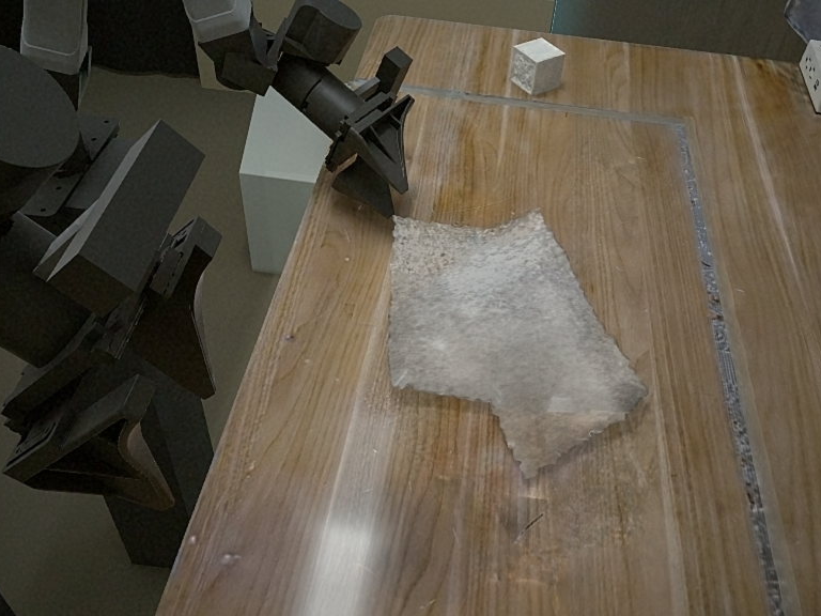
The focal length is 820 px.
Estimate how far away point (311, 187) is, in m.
1.910
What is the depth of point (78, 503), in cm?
162.8
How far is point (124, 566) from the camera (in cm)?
154.3
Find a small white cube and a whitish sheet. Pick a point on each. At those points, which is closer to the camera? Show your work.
Small white cube: pixel (538, 62), depth ~ 112.4 cm
Whitish sheet: pixel (536, 376), depth ~ 77.2 cm
Comparison: 77.2 < 112.4
Closer: whitish sheet
